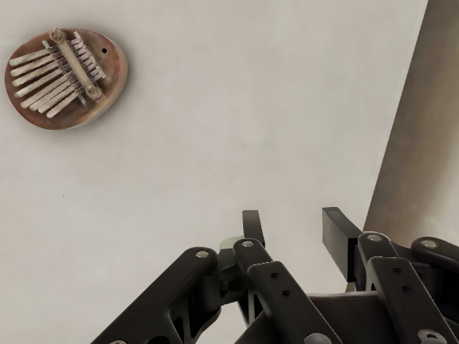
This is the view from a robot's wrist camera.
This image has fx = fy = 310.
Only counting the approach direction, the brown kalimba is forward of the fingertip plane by one inch.
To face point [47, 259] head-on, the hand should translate seven inches to the left and two inches down.
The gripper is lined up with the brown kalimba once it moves five inches to the left and three inches up.
